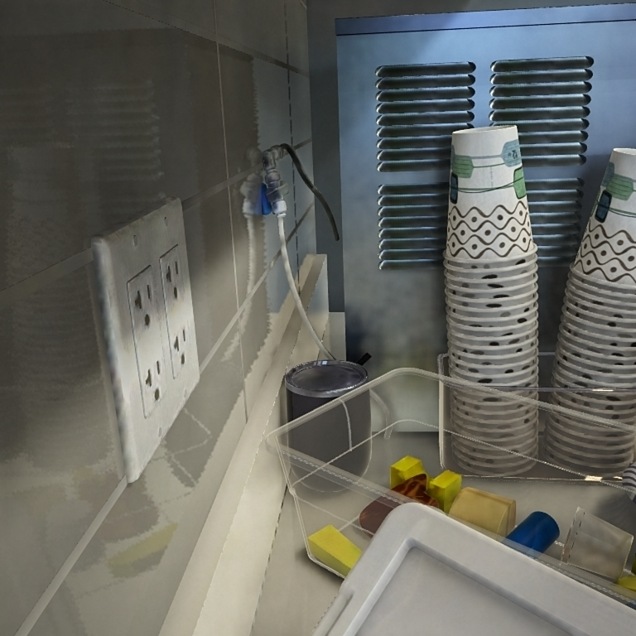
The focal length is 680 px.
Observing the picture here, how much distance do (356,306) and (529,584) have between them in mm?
419

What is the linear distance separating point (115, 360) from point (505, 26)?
1.754ft

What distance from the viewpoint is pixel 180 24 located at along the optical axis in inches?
15.87

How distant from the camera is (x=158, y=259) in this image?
0.342m

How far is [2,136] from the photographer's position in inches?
8.37

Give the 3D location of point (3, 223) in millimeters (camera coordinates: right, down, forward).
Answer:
(-98, -30, 213)

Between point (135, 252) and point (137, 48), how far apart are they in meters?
0.104

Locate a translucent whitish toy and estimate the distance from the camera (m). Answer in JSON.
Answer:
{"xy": [609, 546], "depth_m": 0.522}

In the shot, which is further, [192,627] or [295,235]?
[295,235]

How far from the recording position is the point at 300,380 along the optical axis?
0.664 metres

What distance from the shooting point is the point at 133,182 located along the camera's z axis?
1.067ft

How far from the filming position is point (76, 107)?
26.5 cm

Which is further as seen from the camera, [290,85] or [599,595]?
[290,85]

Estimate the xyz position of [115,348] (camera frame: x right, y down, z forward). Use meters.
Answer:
(-0.086, 0.013, 0.291)

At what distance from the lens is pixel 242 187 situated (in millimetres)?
578

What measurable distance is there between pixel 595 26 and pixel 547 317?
28.9cm

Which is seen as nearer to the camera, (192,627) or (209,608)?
(192,627)

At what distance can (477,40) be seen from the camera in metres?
0.656
